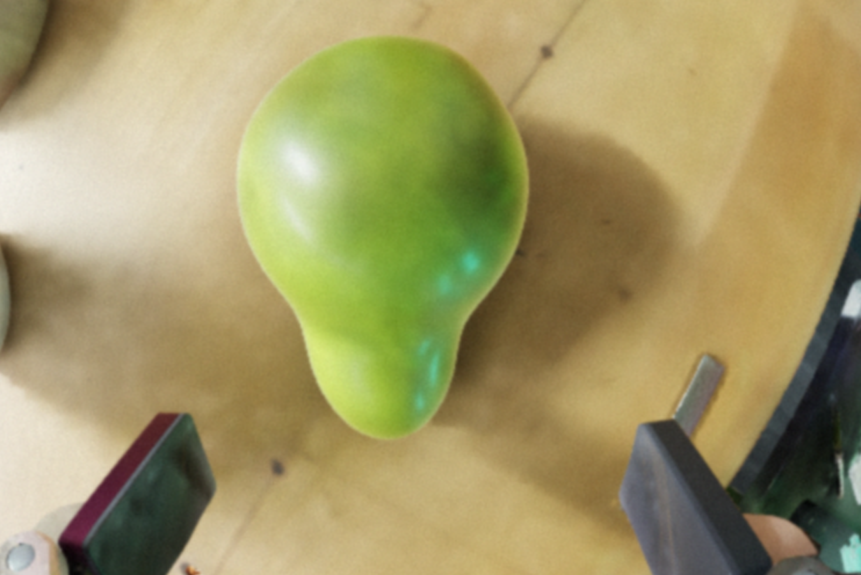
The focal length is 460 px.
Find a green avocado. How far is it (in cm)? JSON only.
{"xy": [385, 252], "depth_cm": 7.3}
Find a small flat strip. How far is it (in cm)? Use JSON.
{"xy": [709, 377], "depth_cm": 13.0}
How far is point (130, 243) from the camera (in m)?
0.131
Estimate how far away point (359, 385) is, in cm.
9.5
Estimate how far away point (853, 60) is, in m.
0.131
